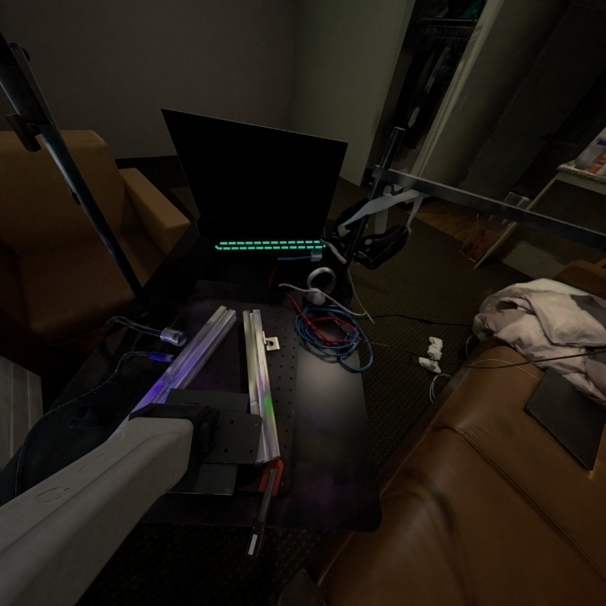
Q: So how much further back is the spot at x=87, y=266 than the spot at x=78, y=306, then, in cm? Reply in plain English.
A: The spot at x=87, y=266 is farther by 15cm.
Q: how far is it the spot at x=225, y=445 to the spot at x=20, y=315
(in cm) Reply in plain English.
A: roughly 105cm
Q: What is the distance between the camera and the spot at x=439, y=564, in cm? Reply in plain English.
A: I'd estimate 50cm.
Q: What's the camera depth reading for the spot at x=20, y=315, in cm? Reply in plain English.
A: That's 81cm.
Q: I'm trying to tell which is farther from the camera, the spot at x=225, y=445 or the spot at x=397, y=413. Reply in plain English.
A: The spot at x=397, y=413 sits farther back.
